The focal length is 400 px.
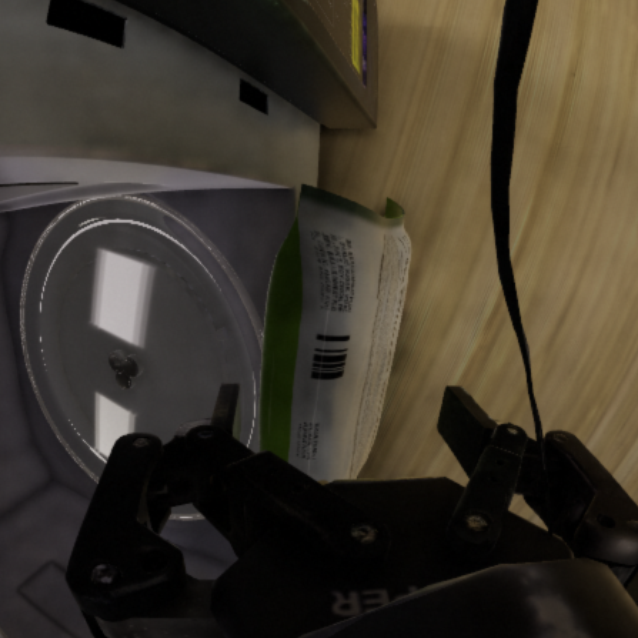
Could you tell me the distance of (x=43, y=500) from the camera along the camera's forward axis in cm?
29.4

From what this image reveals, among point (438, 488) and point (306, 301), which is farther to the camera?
point (306, 301)

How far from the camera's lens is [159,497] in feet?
0.326

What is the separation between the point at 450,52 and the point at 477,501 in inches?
9.04

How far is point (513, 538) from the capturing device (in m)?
0.073

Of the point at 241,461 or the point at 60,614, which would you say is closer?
the point at 241,461

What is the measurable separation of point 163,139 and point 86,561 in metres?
0.101

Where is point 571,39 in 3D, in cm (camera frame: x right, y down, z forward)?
(15.2, -16.9, 16.3)

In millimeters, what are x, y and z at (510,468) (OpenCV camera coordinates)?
(51, 37, 91)

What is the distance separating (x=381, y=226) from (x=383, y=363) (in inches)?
2.85

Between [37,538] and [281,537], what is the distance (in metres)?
0.340

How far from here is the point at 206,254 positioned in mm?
213

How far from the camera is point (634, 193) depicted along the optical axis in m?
0.174

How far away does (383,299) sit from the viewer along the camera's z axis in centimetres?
16.5

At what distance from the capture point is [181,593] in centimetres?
6.0

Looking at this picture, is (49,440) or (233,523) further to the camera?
(49,440)

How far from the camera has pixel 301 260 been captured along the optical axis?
12.6 cm
